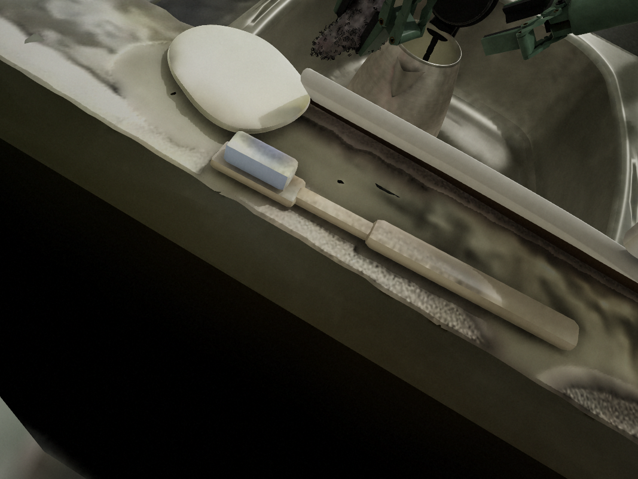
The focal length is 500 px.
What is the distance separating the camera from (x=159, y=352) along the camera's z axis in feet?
0.790

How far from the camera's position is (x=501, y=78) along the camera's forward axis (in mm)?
811

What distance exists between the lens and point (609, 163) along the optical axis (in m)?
0.599

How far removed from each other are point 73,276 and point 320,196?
123 millimetres

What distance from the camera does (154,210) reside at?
0.164 m

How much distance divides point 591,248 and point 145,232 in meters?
0.144

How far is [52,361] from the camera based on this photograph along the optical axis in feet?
1.184

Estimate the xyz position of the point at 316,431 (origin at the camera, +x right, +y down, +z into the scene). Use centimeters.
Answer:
(-0.1, 8.5, 21.9)

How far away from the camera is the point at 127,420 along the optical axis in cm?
38.7

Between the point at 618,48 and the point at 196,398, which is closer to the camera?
the point at 196,398

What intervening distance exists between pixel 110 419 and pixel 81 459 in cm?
40.2

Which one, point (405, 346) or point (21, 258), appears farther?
point (21, 258)

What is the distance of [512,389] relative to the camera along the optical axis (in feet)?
0.541

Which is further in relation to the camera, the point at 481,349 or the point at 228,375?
the point at 228,375

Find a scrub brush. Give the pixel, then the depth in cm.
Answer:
(253, 158), 16.9 cm

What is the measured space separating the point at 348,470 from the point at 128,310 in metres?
0.128

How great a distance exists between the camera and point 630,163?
0.573 m

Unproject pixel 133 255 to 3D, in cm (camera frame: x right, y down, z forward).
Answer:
(-6.8, 0.6, 17.9)
